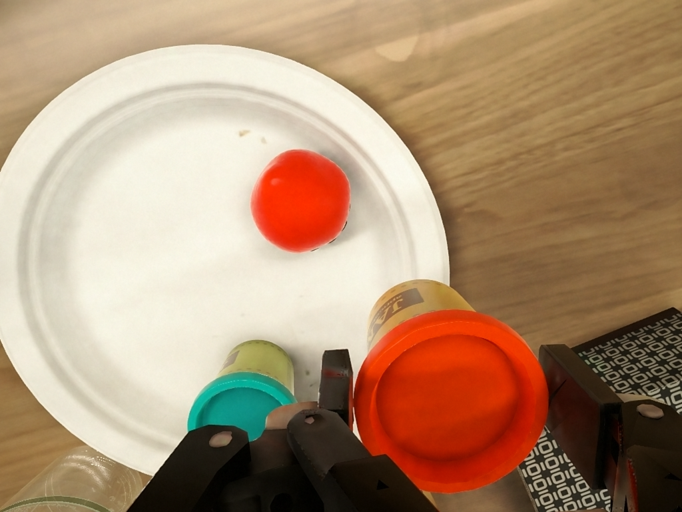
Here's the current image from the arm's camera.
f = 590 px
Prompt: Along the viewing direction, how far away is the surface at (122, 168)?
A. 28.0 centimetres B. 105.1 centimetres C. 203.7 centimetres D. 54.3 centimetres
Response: A.

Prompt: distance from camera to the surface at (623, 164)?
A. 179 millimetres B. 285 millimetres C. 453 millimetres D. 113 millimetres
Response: B.

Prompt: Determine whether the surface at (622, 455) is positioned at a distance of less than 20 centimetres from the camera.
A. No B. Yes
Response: B.

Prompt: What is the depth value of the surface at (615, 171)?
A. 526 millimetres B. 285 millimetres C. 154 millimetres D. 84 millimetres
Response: B.

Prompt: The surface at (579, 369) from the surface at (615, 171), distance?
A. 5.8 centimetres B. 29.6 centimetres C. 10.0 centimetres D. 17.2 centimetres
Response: D.

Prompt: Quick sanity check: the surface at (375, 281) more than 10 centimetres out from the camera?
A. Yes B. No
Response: A.

